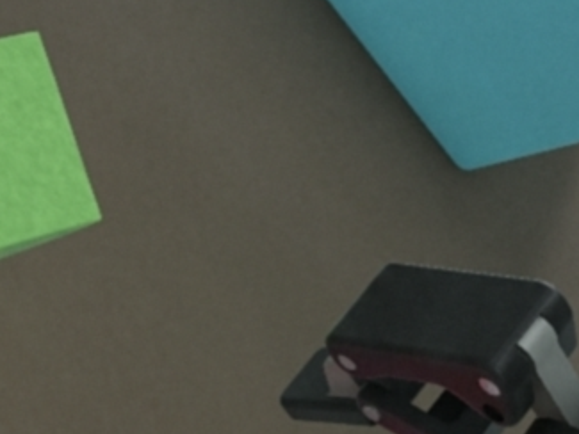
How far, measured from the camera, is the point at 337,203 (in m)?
1.023

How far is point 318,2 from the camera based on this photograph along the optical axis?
1.051 m

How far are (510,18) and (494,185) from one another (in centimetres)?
10.5

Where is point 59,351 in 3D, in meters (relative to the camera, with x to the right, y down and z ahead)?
(-0.076, 0.044, 0.885)

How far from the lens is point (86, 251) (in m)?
0.909

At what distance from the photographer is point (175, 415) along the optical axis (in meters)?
0.920

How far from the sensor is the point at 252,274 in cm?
97.3

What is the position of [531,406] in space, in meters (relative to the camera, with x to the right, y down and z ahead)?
(0.055, 0.043, 0.611)

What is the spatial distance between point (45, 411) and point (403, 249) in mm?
220

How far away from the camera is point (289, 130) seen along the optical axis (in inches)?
39.91

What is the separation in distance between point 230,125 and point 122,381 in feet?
0.417

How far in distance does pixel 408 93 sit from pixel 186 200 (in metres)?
0.149

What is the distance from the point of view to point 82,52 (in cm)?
93.7

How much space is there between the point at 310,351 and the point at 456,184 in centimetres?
13.4

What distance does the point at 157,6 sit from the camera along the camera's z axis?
0.975 metres

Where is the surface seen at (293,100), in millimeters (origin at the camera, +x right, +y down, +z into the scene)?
(1, -44, 1021)

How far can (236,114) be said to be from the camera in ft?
3.254
